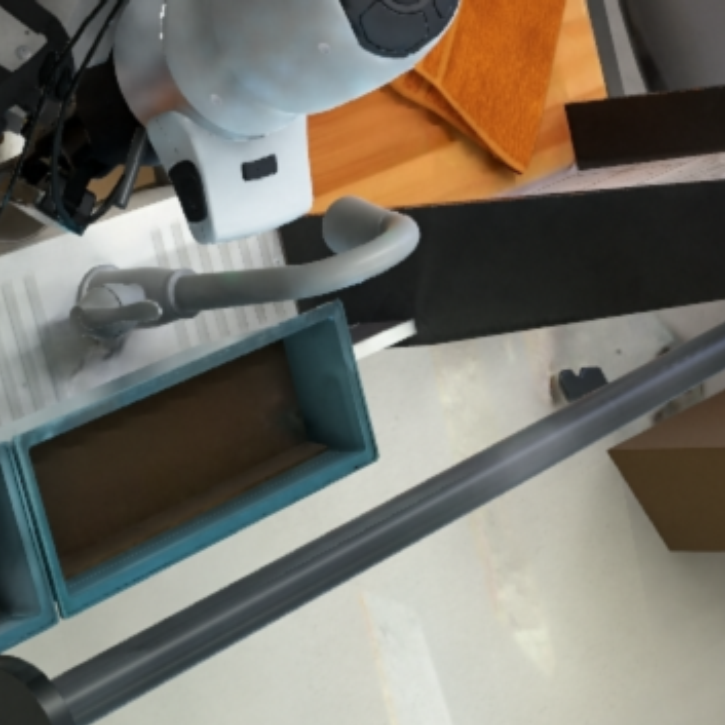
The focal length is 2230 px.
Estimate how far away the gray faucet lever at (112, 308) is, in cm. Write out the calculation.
True size ~ 5.1 cm
Opposite edges: (71, 328), (145, 294)
Apparent size = sqrt((145 - 71)**2 + (328 - 294)**2) = 81 px
Distance = focal length * true size / apparent size = 2230 * 5.1 / 81 = 140.4 cm
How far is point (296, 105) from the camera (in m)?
1.001
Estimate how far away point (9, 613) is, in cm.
116.0
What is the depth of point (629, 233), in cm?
132.3
